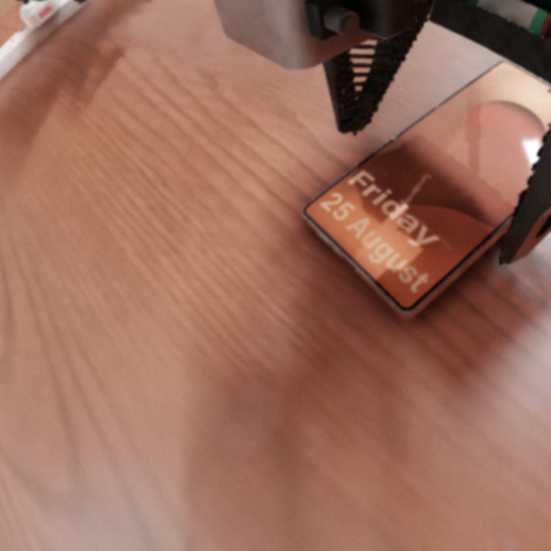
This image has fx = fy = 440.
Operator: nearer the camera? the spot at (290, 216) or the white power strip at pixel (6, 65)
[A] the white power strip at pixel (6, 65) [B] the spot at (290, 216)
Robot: B
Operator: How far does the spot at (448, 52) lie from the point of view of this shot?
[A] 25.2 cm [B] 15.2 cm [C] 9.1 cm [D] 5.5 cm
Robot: A
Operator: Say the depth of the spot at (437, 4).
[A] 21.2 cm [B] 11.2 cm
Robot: B
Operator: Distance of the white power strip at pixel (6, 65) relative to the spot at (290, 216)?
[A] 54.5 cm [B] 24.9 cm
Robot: A
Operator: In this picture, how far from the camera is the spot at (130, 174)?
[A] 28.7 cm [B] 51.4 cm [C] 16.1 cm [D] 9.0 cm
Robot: A
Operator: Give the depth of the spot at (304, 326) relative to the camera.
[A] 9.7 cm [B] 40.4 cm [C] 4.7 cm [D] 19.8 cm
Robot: D
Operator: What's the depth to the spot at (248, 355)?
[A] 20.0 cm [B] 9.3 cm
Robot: A
